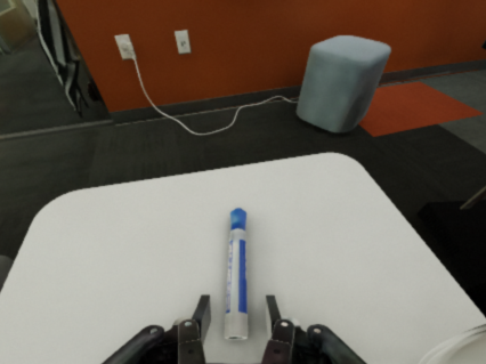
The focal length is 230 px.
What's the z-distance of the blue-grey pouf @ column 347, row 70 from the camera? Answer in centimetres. 117 centimetres
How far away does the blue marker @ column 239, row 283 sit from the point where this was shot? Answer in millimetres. 193 millimetres
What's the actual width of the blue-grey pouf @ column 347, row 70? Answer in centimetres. 44 centimetres
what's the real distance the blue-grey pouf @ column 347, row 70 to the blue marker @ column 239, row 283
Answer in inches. 51 inches
